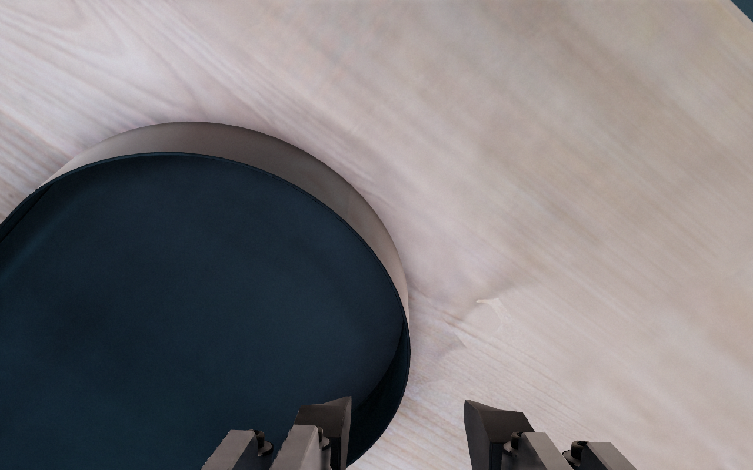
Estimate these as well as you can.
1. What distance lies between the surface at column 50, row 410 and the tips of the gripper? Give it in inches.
Something like 6.9 inches.
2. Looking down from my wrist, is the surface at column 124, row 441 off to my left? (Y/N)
Y
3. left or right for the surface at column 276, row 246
Left, judging by the image.
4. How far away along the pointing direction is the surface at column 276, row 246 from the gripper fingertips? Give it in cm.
Roughly 4.2 centimeters ahead of the tips.
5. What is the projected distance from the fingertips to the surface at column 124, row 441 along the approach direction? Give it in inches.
Still 3.3 inches.
